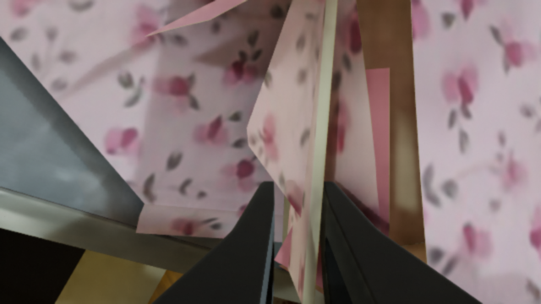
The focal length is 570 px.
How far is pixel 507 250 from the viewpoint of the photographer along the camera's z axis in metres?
0.149

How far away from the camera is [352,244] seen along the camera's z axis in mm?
105

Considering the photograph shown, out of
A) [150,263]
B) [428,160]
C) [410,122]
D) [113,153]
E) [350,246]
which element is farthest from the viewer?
[150,263]

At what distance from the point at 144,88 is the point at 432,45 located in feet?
0.325

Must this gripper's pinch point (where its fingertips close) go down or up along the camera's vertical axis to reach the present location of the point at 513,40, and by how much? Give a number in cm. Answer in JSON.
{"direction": "up", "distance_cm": 4.3}

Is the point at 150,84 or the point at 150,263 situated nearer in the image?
the point at 150,84

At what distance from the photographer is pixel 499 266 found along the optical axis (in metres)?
0.147

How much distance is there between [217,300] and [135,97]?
12.2 cm

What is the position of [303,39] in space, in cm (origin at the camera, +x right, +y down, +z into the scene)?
(0.9, -3.1, 15.9)

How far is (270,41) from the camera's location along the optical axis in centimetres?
21.1

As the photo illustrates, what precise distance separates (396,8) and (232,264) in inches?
5.62

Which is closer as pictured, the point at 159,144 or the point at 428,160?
the point at 428,160

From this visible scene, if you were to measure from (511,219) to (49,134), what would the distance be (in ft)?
0.495

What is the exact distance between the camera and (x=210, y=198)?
0.225m

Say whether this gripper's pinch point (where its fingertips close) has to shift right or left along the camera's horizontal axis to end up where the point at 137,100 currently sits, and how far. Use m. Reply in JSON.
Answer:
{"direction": "left", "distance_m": 0.052}

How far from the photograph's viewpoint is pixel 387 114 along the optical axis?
0.130 meters

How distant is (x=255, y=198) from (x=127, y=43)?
84 millimetres

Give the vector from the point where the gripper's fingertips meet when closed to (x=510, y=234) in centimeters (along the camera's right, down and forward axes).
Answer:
(5.6, 0.9, 0.1)

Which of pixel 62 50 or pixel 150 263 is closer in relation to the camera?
pixel 62 50

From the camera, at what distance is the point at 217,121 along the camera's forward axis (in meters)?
0.213

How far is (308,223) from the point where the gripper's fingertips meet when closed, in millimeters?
7

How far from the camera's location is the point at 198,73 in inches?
7.96

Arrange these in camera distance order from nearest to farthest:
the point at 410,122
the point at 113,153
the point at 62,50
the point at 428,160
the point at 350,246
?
the point at 350,246 → the point at 428,160 → the point at 62,50 → the point at 113,153 → the point at 410,122

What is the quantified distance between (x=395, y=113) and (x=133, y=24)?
0.099 metres

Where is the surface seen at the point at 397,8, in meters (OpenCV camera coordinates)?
(0.046, -0.053, 0.209)

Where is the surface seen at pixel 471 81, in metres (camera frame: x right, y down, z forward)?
(0.051, -0.018, 0.146)

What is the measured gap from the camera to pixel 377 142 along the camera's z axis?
135mm
